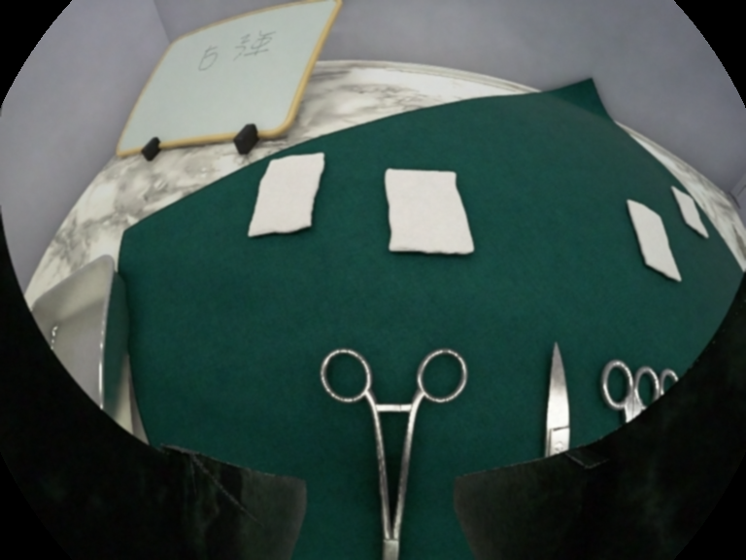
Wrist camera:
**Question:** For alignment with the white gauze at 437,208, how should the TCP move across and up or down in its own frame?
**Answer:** 38mm right; 100mm up

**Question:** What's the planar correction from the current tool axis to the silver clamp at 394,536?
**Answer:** 7mm right; 49mm down

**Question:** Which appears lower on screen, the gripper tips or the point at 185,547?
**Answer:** the point at 185,547

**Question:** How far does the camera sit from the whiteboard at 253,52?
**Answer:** 236mm

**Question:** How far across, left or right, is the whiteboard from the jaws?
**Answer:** 144mm left

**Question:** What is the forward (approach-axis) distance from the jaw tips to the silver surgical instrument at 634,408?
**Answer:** 28mm

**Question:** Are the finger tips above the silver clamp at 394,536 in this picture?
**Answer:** yes

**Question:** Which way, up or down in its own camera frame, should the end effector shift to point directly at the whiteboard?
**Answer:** up

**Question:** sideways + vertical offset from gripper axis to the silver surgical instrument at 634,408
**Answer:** 145mm right; 14mm down

